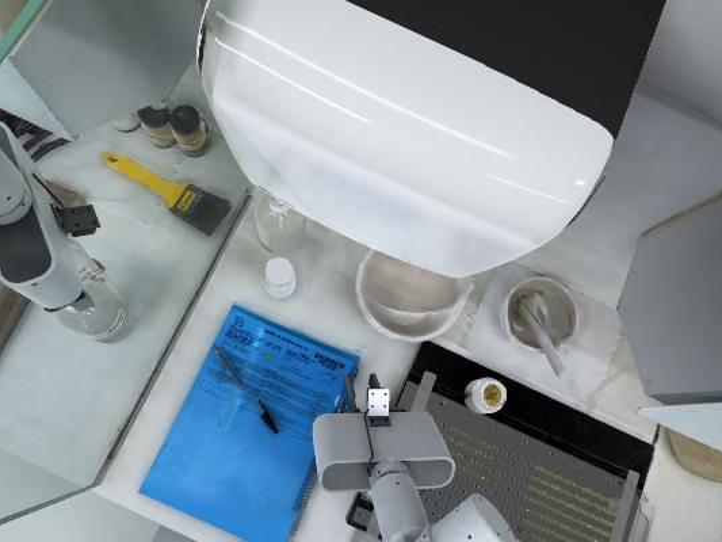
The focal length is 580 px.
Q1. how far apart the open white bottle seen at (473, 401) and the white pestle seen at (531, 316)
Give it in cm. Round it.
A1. About 17cm.

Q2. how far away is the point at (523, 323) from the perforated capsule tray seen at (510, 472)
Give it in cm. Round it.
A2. About 24cm.

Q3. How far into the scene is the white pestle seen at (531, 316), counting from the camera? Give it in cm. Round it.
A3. About 94cm.

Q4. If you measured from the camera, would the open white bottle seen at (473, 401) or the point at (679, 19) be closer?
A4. The point at (679, 19).

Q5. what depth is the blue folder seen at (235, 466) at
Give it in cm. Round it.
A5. About 87cm.

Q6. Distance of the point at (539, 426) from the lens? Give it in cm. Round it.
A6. About 93cm.

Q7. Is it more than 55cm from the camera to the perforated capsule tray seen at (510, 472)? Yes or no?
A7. Yes.

